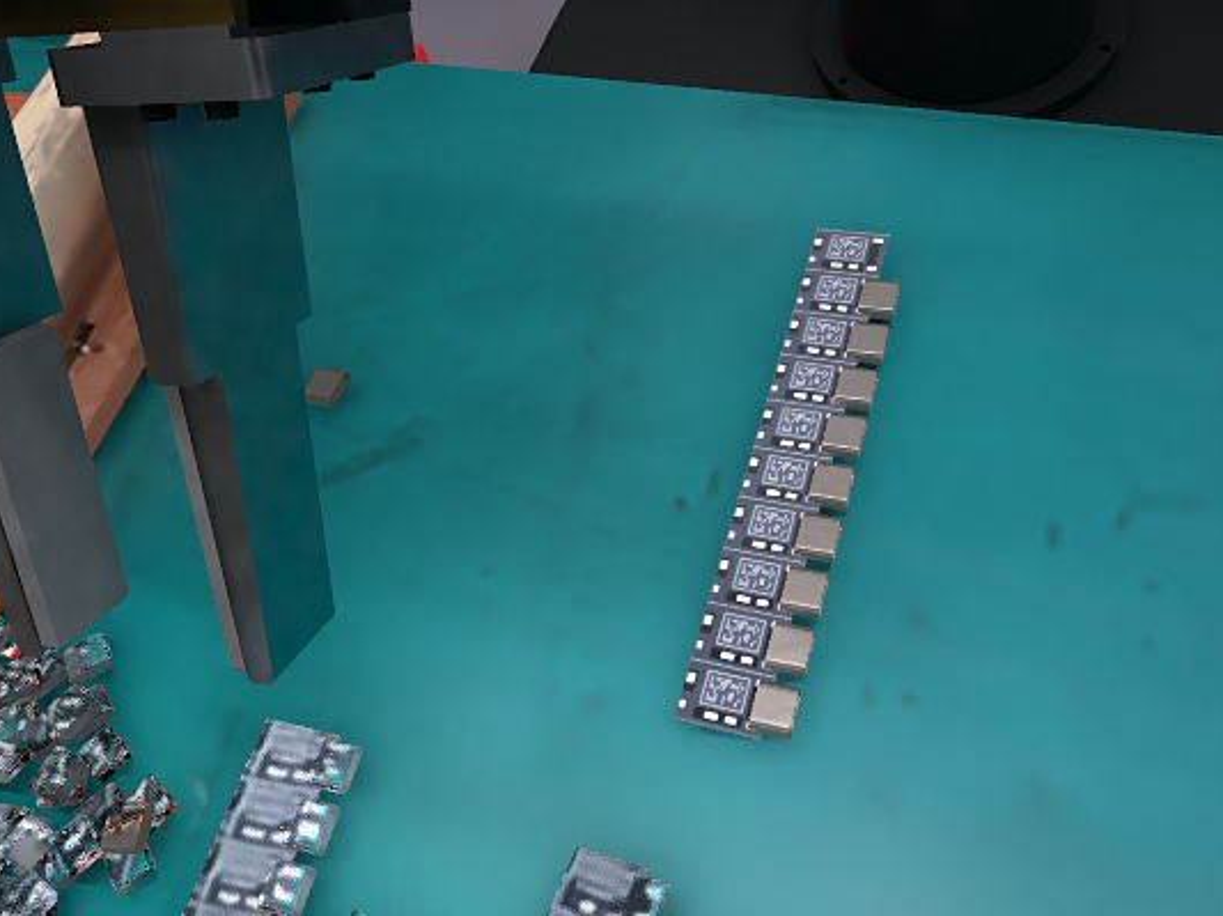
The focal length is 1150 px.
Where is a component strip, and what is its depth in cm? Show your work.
Position in the image: (292, 788)
Edges: (227, 811), (323, 852)
Span in the image = √((323 - 227)² + (852 - 811)²) = 104 px
Real span ≈ 1.9 cm
Depth = focal length × real span / span in the image = 1150 × 1.9 / 104 = 21.0 cm
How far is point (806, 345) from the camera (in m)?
0.228
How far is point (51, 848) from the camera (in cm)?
20.6
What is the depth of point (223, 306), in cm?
14.7
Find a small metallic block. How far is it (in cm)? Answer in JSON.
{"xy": [26, 850], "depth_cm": 20.4}
